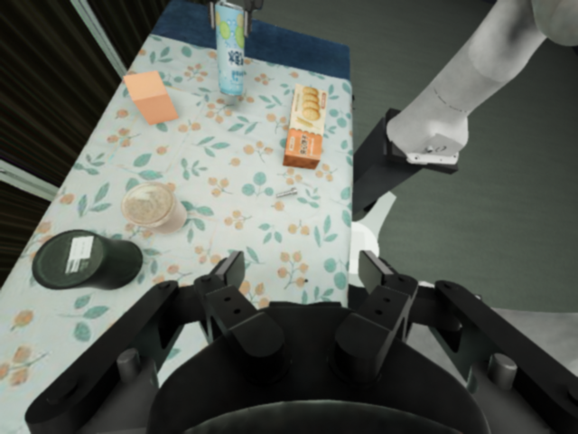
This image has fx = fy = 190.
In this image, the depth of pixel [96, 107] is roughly 78.0 centimetres.
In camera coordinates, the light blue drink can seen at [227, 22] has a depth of 36.5 centimetres.
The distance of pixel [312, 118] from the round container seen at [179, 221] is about 38.9 centimetres.
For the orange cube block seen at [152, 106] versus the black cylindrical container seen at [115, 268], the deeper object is the orange cube block.
